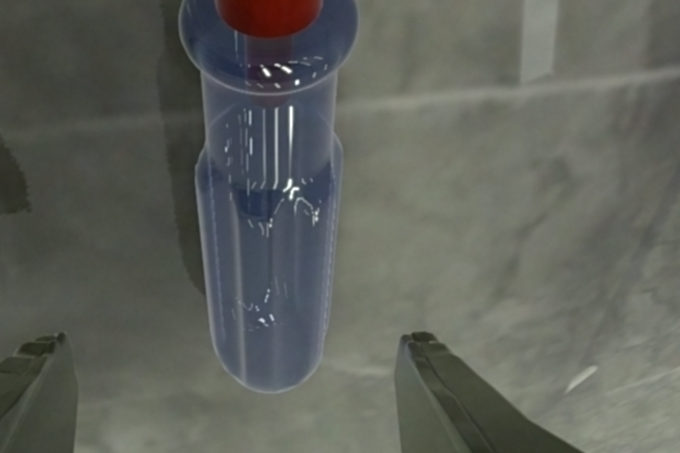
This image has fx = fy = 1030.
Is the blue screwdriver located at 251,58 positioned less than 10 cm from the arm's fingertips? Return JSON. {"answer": true}
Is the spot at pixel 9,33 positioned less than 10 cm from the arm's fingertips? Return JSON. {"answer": true}
